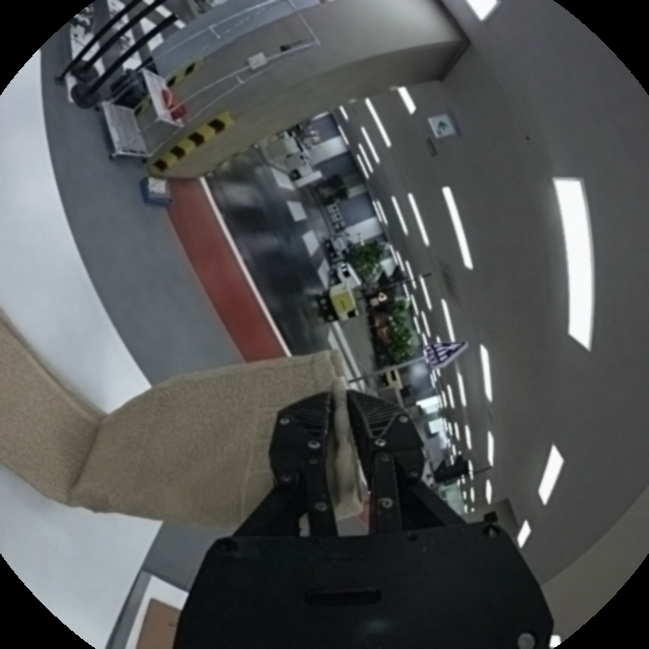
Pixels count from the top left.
From where this photo was taken, how far away is the spot at pixel (x=179, y=466)? Answer: 17.9 cm
Measure how much further back the rack seen at (x=161, y=117) is relative to the white box seen at (x=179, y=598). Answer: 50.2 cm
whether the spot at pixel (x=84, y=410) is farther from the viewer than the spot at pixel (x=150, y=364)
(Y/N) Answer: N
please estimate depth for the spot at pixel (x=280, y=360) Answer: 26.0 cm
Estimate depth: the spot at pixel (x=143, y=281). Answer: 142.1 cm
camera to the spot at pixel (x=43, y=420) distance pls Answer: 21.9 cm
So how far is the white box seen at (x=179, y=598) from the rack seen at (x=161, y=117)? Answer: 264.3 cm
